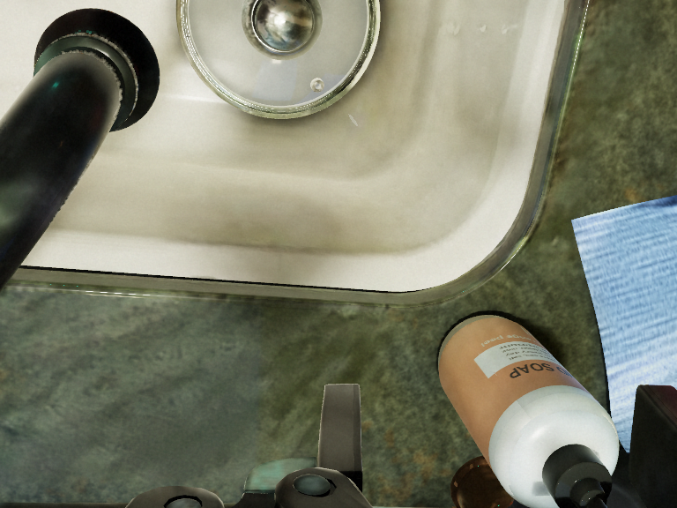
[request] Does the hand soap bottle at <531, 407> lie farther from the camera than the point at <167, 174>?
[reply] no
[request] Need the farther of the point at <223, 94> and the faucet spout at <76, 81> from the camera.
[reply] point at <223, 94>
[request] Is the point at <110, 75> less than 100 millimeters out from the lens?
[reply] no
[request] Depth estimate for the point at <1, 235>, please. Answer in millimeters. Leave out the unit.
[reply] 173
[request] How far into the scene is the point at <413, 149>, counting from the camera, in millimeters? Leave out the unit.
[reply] 631
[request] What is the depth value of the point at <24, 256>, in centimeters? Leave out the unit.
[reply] 18.1
